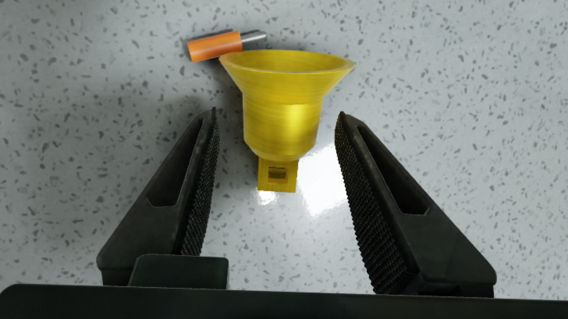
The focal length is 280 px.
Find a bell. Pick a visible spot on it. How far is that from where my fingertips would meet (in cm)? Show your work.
Where the fingertips would meet: pixel (277, 124), depth ≈ 12.1 cm
Bell: pixel (271, 83), depth ≈ 9.5 cm
Ahead = object depth - fingertip depth = 9.5 - 12.1 = -2.6 cm
Right of the fingertips ≈ -0.5 cm
Down from the fingertips ≈ -1.3 cm
Distance = √(ahead² + right² + down²) = √((-2.6)² + (-0.5)² + (-1.3)²) = 2.9 cm
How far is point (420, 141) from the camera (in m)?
0.16
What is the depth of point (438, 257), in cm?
6.4
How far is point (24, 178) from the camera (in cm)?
13.4
